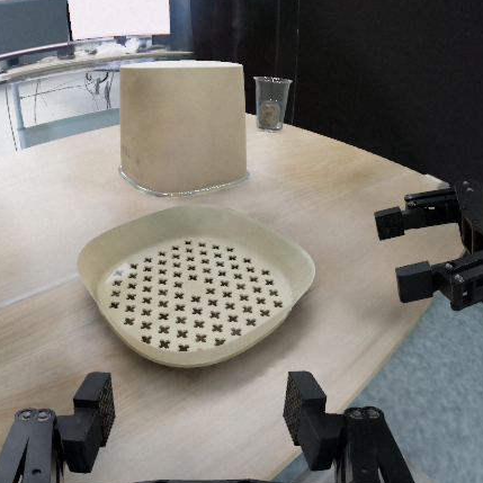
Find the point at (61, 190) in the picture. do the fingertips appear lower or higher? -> lower
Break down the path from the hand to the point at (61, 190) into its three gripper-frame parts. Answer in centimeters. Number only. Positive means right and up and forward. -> [-15.2, 8.1, 28.8]
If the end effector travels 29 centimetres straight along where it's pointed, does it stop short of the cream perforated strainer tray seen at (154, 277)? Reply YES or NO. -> NO
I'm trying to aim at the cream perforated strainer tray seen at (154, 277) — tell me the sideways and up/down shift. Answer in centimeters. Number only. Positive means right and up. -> [-2.8, 1.2]
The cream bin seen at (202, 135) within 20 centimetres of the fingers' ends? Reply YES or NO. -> NO
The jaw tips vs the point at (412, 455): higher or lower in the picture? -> higher
